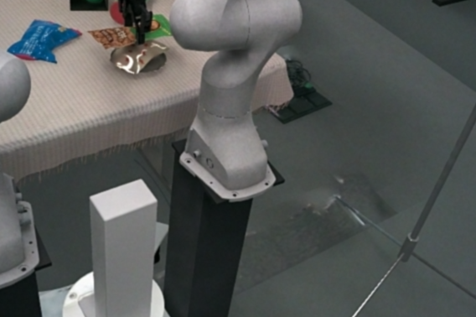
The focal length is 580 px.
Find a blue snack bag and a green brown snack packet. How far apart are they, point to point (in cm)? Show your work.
Blue snack bag: at (43, 32), depth ≈ 146.7 cm
Green brown snack packet: at (109, 35), depth ≈ 139.5 cm
Gap across the image ≈ 18.6 cm
Depth gap = 146.7 - 139.5 = 7.2 cm
Distance = sqrt(gap across the image^2 + depth gap^2) = sqrt(18.6^2 + 7.2^2) = 19.9 cm
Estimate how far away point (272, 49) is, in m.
1.098
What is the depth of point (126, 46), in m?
1.483
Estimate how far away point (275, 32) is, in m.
1.070
